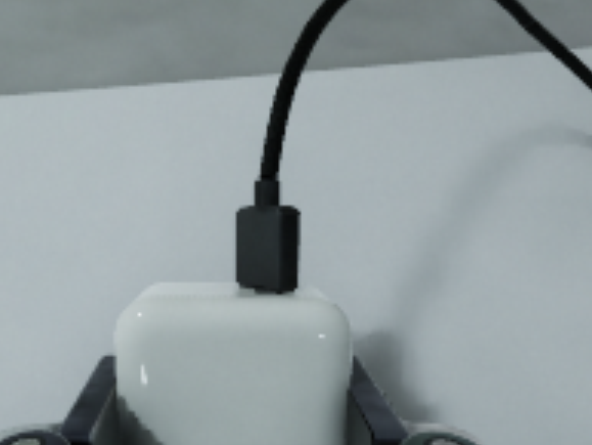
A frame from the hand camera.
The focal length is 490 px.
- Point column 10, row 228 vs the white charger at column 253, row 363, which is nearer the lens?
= white charger at column 253, row 363
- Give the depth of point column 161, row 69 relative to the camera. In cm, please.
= 24.2
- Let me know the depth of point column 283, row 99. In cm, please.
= 10.1
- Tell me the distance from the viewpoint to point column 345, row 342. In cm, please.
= 8.9
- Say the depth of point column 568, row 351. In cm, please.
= 15.0
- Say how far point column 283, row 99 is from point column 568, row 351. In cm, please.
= 11.2
